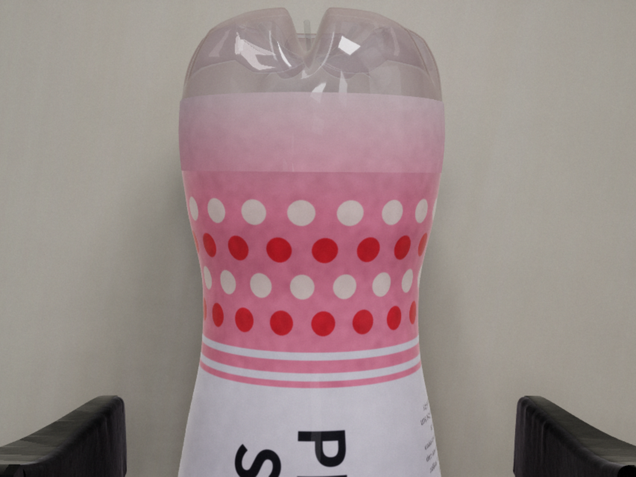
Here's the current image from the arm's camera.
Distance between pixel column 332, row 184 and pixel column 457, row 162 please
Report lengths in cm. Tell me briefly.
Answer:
I get 7.8 cm.
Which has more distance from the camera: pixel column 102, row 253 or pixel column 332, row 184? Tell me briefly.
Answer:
Farther: pixel column 102, row 253
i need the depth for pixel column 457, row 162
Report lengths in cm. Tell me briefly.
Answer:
Around 26.5 cm.
